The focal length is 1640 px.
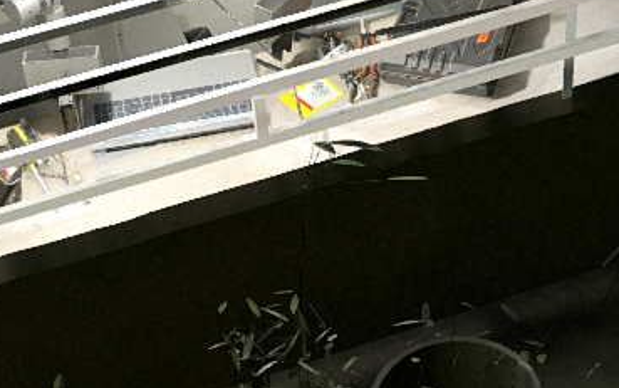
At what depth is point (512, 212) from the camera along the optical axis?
358.1 centimetres

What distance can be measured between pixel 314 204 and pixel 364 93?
252mm

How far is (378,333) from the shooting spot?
12.096ft

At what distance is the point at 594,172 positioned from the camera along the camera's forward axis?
3591 mm

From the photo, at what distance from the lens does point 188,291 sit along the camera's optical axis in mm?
3383

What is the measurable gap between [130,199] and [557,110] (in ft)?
2.97

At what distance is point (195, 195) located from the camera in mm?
3208

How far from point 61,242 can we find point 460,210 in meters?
0.88

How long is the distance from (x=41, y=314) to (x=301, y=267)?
0.53m

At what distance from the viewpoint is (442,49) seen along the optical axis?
11.054ft

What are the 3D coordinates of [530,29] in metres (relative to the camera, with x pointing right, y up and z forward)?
(0.475, 0.352, 3.515)

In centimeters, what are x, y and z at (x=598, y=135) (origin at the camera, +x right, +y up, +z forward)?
(61.9, 12.6, 351.7)

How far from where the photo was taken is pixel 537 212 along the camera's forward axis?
142.17 inches

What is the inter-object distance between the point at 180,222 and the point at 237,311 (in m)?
0.33

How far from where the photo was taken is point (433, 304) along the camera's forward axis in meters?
3.69

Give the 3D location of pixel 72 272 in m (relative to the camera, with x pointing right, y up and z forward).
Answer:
(-0.467, -0.156, 3.233)

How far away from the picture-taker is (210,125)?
131.13 inches

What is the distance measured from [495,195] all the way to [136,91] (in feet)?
2.62
